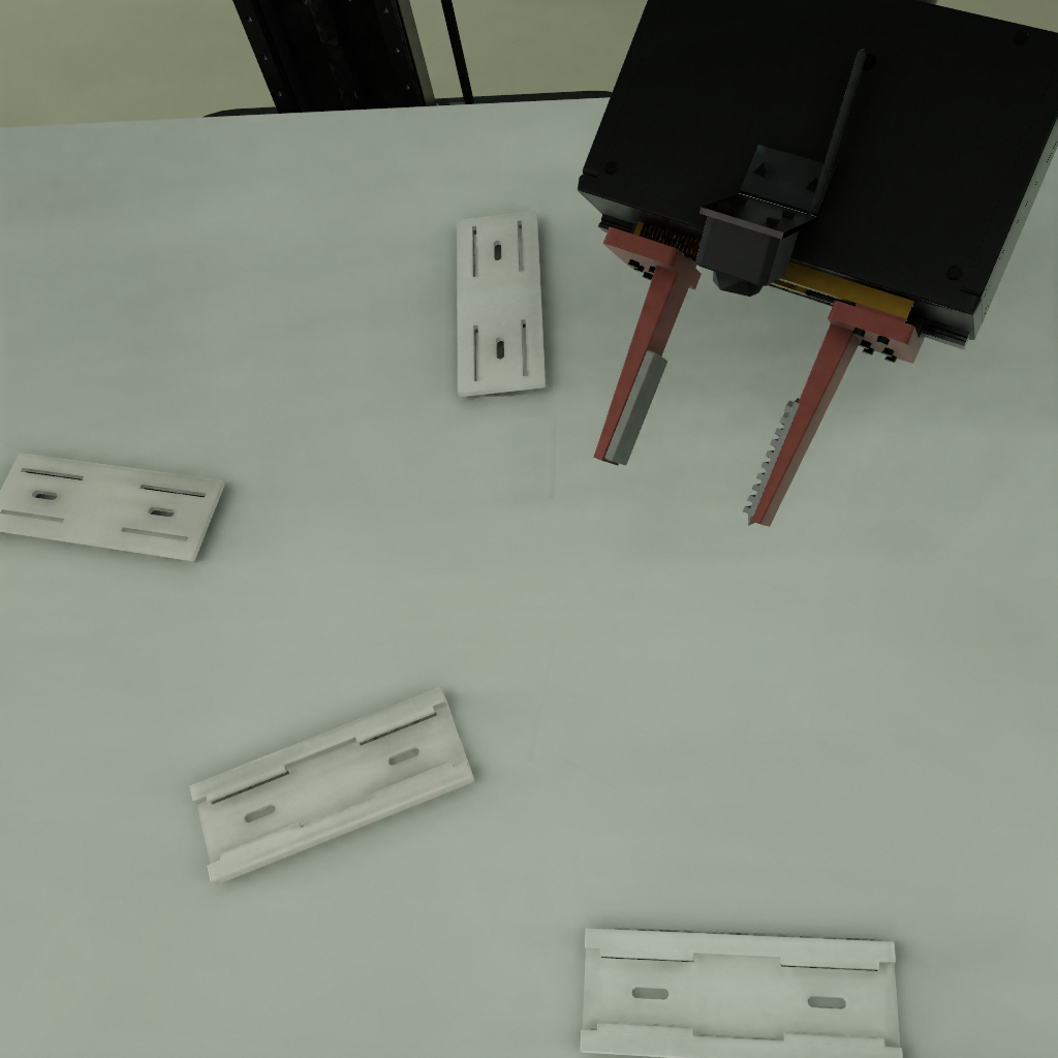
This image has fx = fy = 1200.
Prompt: gripper aperture needed for the white slotted plate at [351, 799], in inches? Format: JSON
Response: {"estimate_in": 1.6}

Prompt: Please tell me how long the white slotted plate at [351, 799] is. (Unit: inches) Format: JSON
Response: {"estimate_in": 4.2}

